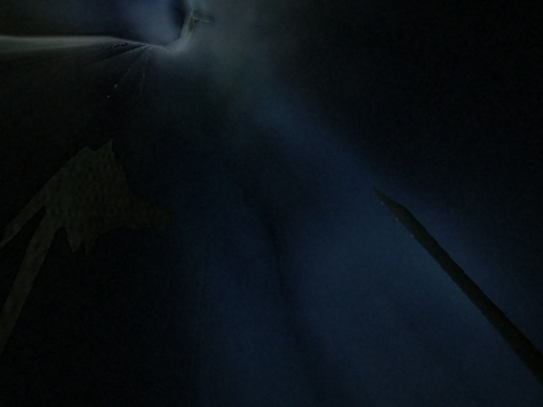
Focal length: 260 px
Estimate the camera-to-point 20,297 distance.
5.8 cm
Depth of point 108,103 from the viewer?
12.1 cm
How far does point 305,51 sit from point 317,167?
3.2 cm
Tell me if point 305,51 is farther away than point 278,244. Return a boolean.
False
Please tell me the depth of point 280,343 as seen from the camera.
7.4 cm
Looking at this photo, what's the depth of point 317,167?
8.2 cm
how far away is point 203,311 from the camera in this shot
7.0 cm
